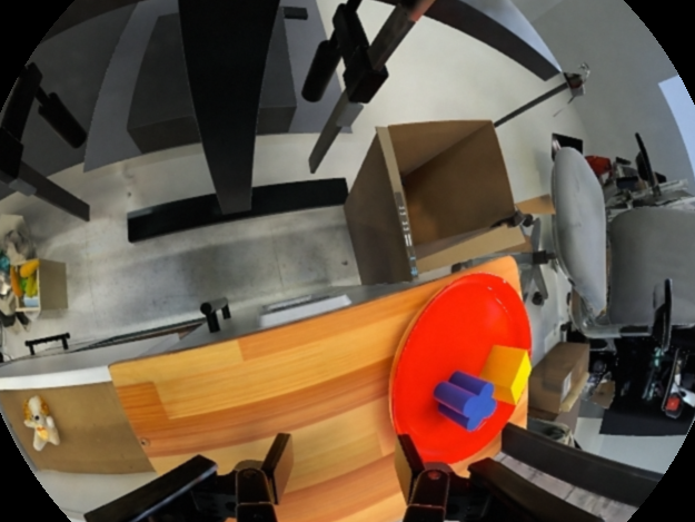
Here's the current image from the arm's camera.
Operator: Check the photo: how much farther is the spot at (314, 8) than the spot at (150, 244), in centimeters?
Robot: 28 centimetres
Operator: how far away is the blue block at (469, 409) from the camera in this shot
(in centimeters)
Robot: 16 centimetres
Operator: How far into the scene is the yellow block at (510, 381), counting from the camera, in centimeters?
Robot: 18 centimetres
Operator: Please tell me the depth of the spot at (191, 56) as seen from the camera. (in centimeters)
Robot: 15 centimetres
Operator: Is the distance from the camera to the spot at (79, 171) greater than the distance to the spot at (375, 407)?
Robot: yes
